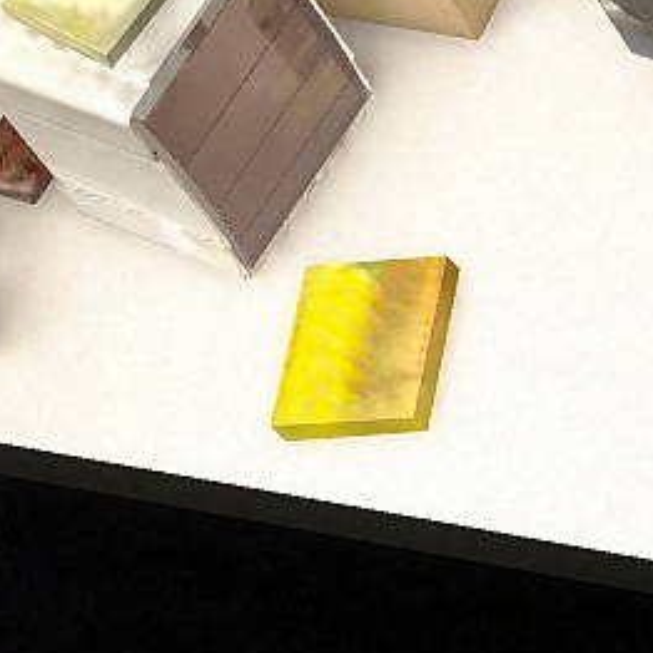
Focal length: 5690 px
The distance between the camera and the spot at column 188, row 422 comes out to 2.70 metres.
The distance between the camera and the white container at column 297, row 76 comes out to 2.69 metres.
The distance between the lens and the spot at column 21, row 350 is 2.77 metres.
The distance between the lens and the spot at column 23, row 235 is 2.81 metres.
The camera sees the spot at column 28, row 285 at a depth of 2.79 metres.
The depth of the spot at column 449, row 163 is 2.72 metres.
